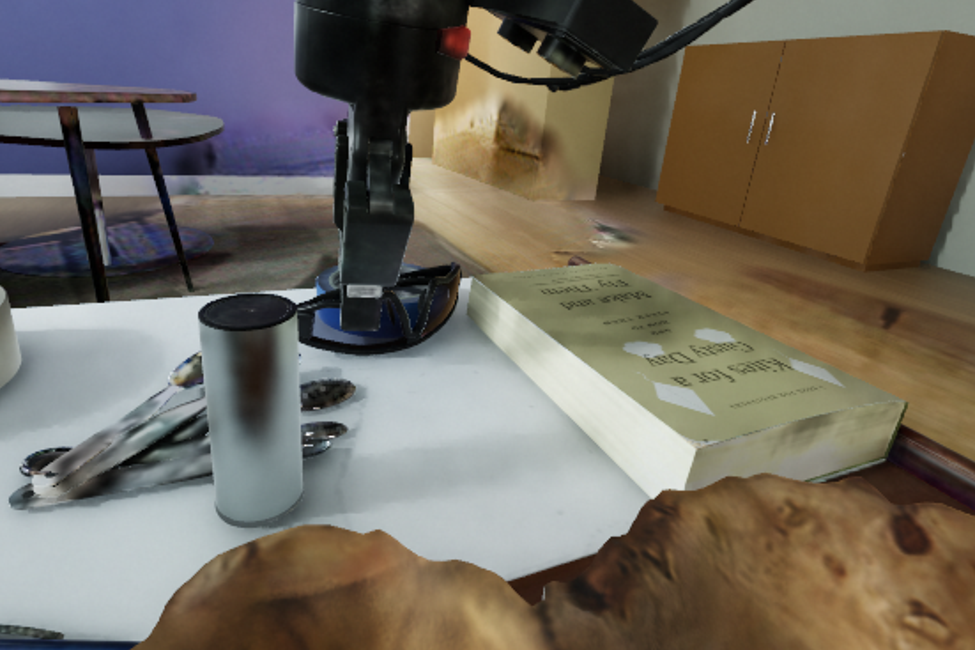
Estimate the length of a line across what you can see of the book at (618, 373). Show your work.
Physical size ~ 22.5 cm
Opposite edges: (467, 302), (831, 474)
Size in the image = sqrt((831 - 467)**2 + (474 - 302)**2) = 403 px
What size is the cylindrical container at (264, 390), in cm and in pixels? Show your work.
Physical size ~ 8.6 cm
Opposite edges: (246, 294), (258, 527)
Size in the image = sqrt((258 - 246)**2 + (527 - 294)**2) = 233 px
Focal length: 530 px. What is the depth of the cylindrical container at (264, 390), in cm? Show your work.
Depth = focal length * physical size / size in the image = 530 * 8.6 / 233 = 19.6 cm
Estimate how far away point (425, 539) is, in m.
0.20
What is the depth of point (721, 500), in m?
0.16
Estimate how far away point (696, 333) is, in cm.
30.6
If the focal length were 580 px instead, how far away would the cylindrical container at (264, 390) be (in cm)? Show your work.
Depth = focal length * physical size / size in the image = 580 * 8.6 / 233 = 21.4 cm
